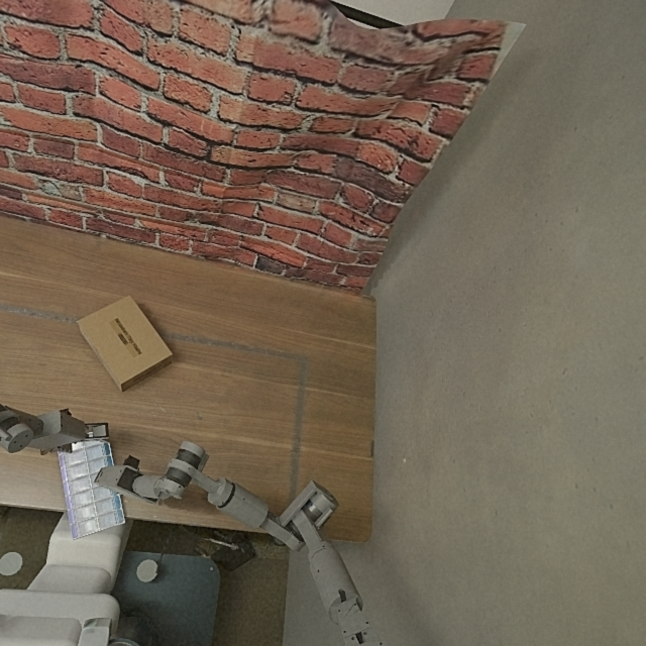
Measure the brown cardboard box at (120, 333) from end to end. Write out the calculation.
True span ≈ 21.2 cm
Opposite edges: (103, 308), (149, 376)
Span in pixels = √((149 − 103)² + (376 − 308)²) = 82 px
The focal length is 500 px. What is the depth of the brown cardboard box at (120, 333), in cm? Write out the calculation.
Distance = focal length × true span ÷ span in pixels = 500 × 21.2 ÷ 82 = 129.3 cm
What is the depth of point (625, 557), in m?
0.628
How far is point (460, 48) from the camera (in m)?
0.926
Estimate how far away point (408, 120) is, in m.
1.094
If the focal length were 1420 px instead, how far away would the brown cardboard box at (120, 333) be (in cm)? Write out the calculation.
Distance = focal length × true span ÷ span in pixels = 1420 × 21.2 ÷ 82 = 367.1 cm
